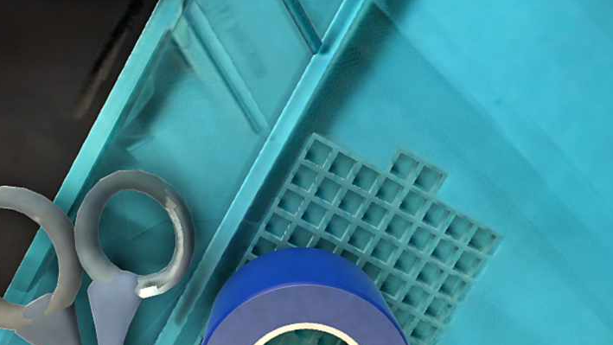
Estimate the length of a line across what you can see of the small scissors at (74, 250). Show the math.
Physical span ~ 5.2 cm
Opposite edges: (7, 329), (143, 171)
Span in the image = sqrt((143 - 7)**2 + (329 - 171)**2) = 208 px
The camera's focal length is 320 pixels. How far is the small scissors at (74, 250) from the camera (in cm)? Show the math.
Depth = focal length * physical span / span in the image = 320 * 5.2 / 208 = 8.0 cm
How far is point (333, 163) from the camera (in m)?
0.10
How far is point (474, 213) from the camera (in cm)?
9.5
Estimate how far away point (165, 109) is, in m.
0.09
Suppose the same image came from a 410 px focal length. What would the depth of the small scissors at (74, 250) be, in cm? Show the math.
Depth = focal length * physical span / span in the image = 410 * 5.2 / 208 = 10.2 cm
